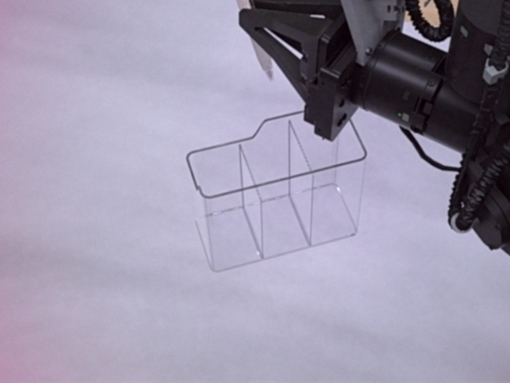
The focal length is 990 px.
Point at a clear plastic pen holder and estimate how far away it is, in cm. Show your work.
Location: (263, 184)
Opposite edges: (194, 208), (366, 162)
Span in the image = sqrt((366 - 194)**2 + (208 - 162)**2) = 178 px
True span ~ 13.7 cm
Distance = focal length * true span / span in the image = 990 * 13.7 / 178 = 76.2 cm
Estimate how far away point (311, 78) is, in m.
0.66
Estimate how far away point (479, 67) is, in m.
0.57
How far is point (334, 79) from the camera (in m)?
0.61
